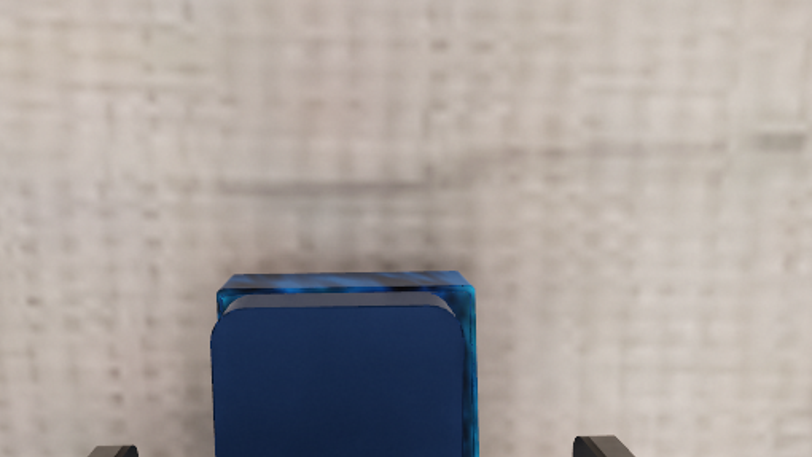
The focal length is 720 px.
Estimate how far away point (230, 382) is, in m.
0.167
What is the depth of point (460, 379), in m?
0.167
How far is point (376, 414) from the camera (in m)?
0.168
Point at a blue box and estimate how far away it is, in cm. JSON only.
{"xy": [351, 438], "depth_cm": 16.9}
